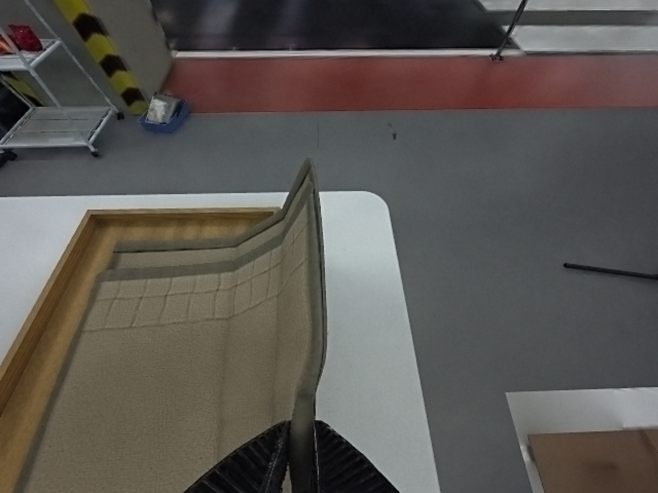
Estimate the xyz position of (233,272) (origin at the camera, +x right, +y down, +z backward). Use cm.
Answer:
(-11.5, 3.2, -31.4)

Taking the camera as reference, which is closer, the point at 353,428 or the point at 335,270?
the point at 353,428

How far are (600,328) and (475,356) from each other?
56.4cm

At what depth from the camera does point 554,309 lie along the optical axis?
3.659 ft

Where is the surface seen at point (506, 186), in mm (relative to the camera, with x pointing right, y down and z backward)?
(1015, -344, -1484)

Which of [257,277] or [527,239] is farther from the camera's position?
[527,239]

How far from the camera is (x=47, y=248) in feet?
1.145

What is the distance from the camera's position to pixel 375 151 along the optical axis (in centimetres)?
163.5

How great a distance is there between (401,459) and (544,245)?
1454 millimetres

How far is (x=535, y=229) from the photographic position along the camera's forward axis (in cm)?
133.0

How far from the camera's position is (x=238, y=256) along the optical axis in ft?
1.078

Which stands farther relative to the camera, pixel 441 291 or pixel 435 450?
pixel 441 291

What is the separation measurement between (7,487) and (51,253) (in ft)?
0.824

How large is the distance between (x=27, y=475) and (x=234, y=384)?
7.23 inches

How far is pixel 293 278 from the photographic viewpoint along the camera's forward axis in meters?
0.200

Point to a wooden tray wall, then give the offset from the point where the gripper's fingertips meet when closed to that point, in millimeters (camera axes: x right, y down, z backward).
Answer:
[104,214], offset (-289, -128, -230)

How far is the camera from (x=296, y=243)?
8.64 inches

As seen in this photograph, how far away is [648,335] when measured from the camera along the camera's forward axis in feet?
3.481
